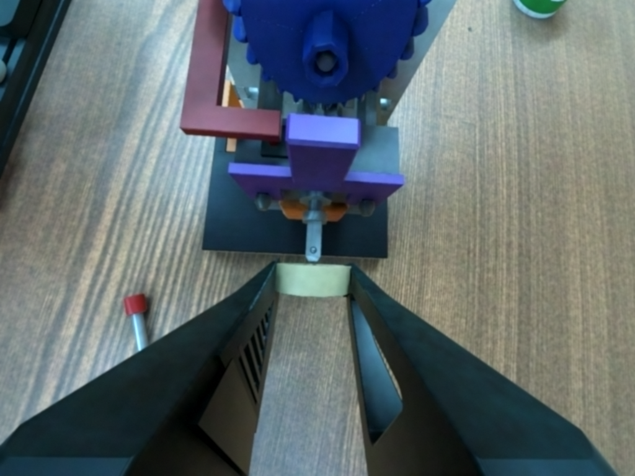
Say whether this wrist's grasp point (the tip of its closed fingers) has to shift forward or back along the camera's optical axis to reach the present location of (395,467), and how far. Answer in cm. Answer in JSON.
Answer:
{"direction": "back", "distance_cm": 5.5}

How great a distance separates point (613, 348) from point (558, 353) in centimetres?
5.9

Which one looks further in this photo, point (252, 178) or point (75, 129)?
point (75, 129)

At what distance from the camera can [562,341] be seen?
0.190 meters

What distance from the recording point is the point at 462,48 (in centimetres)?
22.8

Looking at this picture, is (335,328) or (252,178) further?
(335,328)

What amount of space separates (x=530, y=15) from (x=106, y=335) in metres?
0.576

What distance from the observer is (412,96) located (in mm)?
216

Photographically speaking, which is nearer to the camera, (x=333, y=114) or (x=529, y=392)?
(x=333, y=114)

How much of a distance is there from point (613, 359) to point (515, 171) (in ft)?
0.674

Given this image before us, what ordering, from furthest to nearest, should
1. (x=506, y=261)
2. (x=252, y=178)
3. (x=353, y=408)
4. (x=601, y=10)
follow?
(x=601, y=10) → (x=506, y=261) → (x=353, y=408) → (x=252, y=178)

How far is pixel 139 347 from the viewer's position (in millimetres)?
160

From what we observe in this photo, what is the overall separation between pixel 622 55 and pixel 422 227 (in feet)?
1.139

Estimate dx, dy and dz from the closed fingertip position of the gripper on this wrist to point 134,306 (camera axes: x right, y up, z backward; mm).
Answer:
(-149, -40, -61)

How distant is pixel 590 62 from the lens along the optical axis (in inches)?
9.29

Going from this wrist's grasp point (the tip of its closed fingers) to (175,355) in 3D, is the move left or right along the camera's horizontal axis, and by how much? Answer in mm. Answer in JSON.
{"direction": "left", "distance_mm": 25}

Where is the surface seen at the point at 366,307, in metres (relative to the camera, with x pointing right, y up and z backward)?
(0.016, -0.023, -0.066)

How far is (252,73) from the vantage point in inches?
4.90

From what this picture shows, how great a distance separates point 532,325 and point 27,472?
301 mm

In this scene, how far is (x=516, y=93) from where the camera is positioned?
0.224 metres

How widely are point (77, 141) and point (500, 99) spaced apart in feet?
1.471

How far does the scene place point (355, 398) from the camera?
0.173 m

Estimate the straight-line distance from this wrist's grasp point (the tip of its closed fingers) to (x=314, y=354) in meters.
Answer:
0.116

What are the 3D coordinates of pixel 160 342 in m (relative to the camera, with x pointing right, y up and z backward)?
(-0.033, -0.022, -0.041)

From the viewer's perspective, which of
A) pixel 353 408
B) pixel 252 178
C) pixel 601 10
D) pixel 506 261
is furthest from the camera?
pixel 601 10

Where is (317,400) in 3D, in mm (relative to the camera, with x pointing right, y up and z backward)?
(0, -143, -171)

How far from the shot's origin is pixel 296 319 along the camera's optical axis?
0.587 feet
